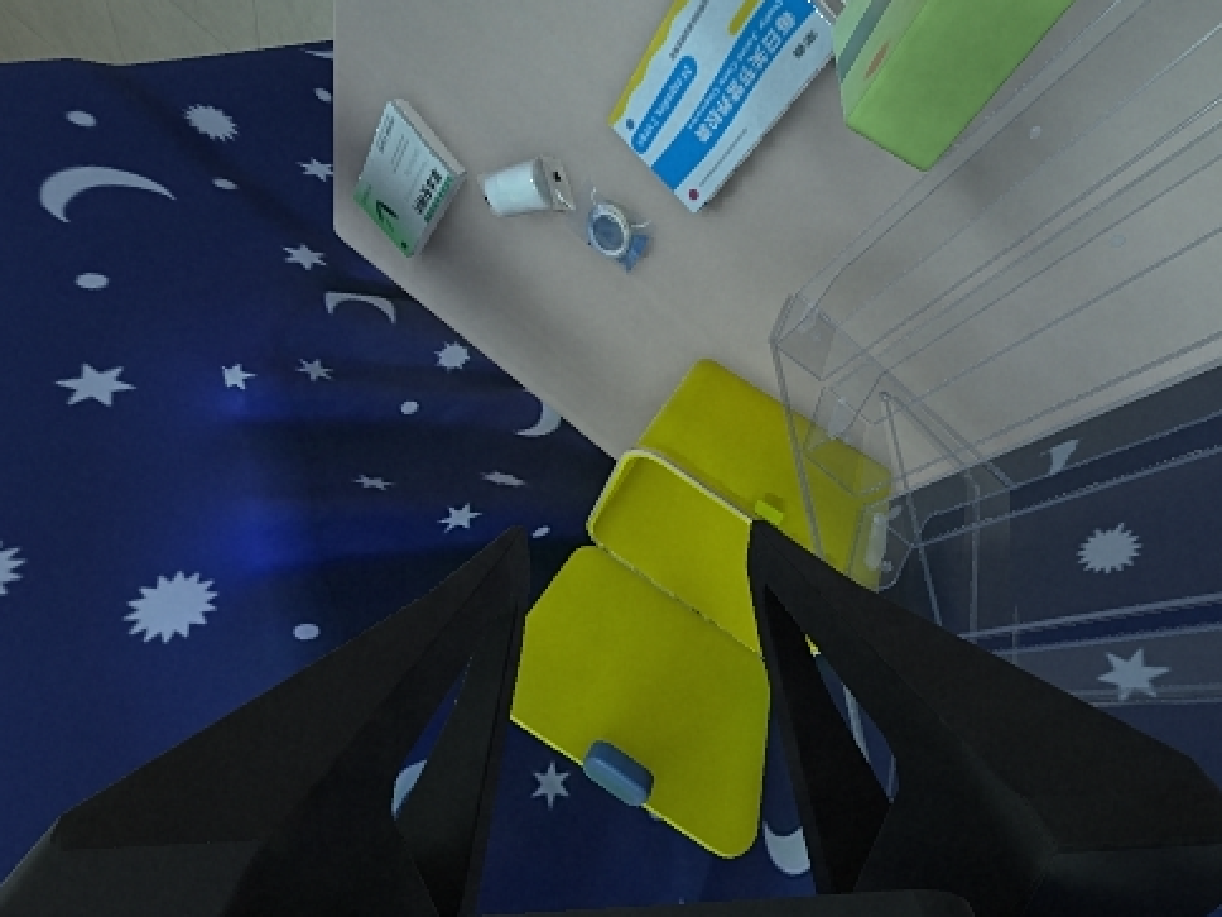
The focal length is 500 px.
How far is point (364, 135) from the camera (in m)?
0.449
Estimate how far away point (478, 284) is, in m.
0.505
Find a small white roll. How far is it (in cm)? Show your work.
Pixel: (516, 185)
Edge pixels: (487, 203), (565, 179)
Apparent span = √((565 - 487)² + (203 - 179)²) = 82 px
Actual span ≈ 6.7 cm
Distance from the camera = focal length · actual span / apparent span = 500 · 6.7 / 82 = 40.9 cm
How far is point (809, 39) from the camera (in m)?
0.253
